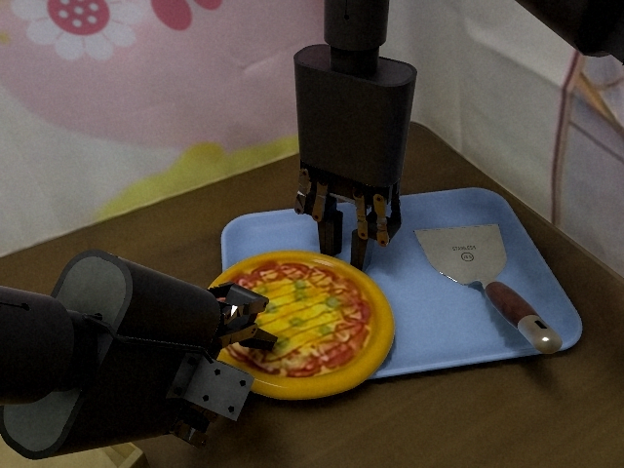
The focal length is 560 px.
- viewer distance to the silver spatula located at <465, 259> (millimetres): 565
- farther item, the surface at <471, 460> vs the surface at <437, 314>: surface at <437, 314>
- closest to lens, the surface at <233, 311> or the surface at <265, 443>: surface at <233, 311>
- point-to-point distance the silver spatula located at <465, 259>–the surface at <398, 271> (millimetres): 71
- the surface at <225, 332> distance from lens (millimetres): 364
